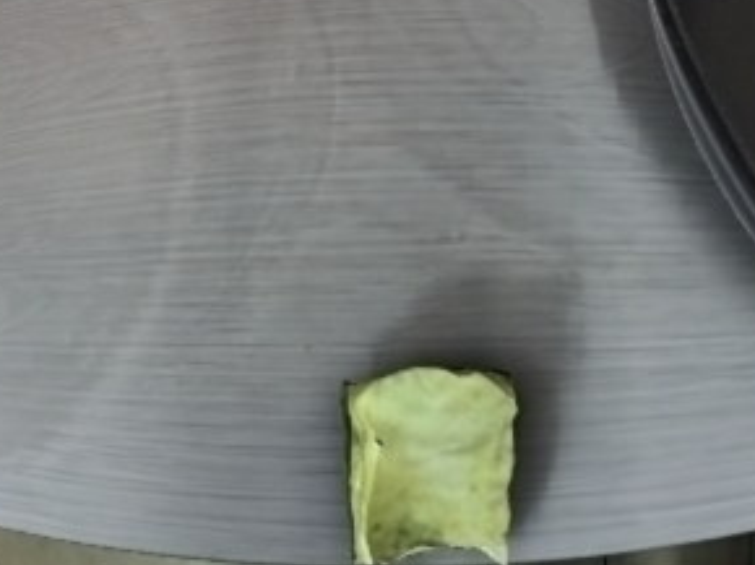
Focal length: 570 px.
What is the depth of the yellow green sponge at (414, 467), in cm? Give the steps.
True span ≈ 5.4 cm
Endpoints: (344, 467), (512, 467)
Span in pixels = 512 − 344 = 168 px
Distance = focal length × true span ÷ span in pixels = 570 × 5.4 ÷ 168 = 18.3 cm
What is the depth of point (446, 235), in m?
0.206
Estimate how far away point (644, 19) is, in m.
0.223
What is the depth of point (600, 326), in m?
0.200
